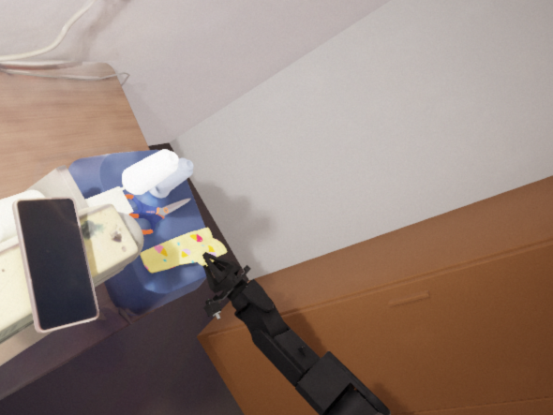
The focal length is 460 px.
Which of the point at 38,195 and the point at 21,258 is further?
the point at 38,195

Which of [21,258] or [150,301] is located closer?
[21,258]

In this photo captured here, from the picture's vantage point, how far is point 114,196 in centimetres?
81.2

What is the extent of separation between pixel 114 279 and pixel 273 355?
0.371 m

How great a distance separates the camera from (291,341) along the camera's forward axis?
1.013 meters

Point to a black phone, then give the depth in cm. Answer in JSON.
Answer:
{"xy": [48, 247], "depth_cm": 58.9}

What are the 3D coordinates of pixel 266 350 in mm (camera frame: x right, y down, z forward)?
(-22, 313, 1010)

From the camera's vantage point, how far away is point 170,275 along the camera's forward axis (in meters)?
1.012

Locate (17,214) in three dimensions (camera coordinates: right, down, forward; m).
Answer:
(-0.320, 0.008, 0.573)

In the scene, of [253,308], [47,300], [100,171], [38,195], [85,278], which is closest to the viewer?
[47,300]

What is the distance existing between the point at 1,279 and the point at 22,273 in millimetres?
25

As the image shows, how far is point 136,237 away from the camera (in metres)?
0.740

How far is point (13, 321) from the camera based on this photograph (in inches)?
21.45

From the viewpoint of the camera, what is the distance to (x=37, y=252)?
57.8 centimetres

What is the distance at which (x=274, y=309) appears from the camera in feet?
3.493

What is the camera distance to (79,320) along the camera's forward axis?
1.929 ft

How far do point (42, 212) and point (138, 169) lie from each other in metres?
0.189

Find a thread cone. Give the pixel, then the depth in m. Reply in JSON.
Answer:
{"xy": [156, 165], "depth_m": 0.736}

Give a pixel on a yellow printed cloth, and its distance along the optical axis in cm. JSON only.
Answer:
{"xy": [163, 259], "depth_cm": 100.1}

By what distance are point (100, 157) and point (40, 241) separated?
1.438 ft
